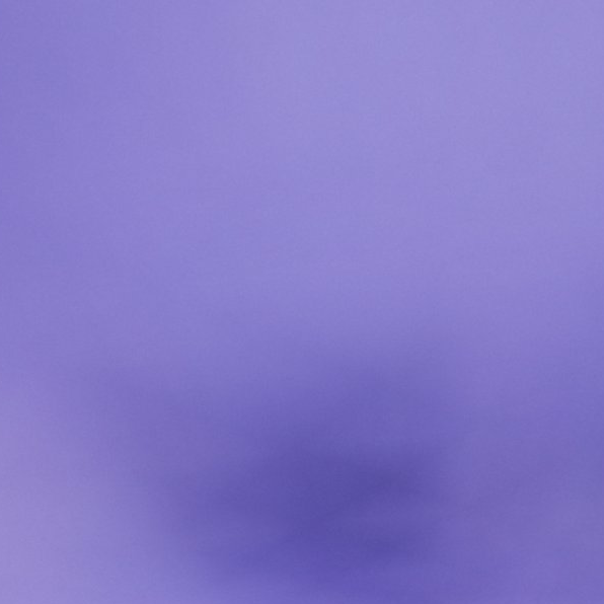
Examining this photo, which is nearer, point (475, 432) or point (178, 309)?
point (178, 309)

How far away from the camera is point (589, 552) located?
0.479 feet

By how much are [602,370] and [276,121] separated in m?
0.065

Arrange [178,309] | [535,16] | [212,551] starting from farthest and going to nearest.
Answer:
1. [212,551]
2. [178,309]
3. [535,16]

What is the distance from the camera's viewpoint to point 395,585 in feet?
0.500

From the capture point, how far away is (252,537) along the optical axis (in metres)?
0.130

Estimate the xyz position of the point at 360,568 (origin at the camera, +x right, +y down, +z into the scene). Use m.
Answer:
(0.013, 0.061, 0.144)

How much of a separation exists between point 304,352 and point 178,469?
3.7 centimetres

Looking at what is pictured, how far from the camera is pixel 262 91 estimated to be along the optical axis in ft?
0.206

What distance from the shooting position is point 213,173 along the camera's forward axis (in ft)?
0.226

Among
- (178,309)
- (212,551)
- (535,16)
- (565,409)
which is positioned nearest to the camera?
(535,16)

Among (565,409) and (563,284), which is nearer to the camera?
(563,284)

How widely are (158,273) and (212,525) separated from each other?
67 mm

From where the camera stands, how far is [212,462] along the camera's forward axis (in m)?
0.109

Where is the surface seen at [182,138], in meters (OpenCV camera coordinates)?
(-0.012, -0.017, 0.066)

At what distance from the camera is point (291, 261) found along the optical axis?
0.257 ft

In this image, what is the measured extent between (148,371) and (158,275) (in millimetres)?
19

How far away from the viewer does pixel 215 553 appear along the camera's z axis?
0.439 ft

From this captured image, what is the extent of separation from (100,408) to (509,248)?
0.063 meters

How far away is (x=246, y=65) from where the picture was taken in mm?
61

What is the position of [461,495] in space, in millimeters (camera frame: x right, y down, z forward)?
(31, 37, 123)

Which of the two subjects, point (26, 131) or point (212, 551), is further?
point (212, 551)

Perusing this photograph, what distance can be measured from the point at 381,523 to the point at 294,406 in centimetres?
4.5
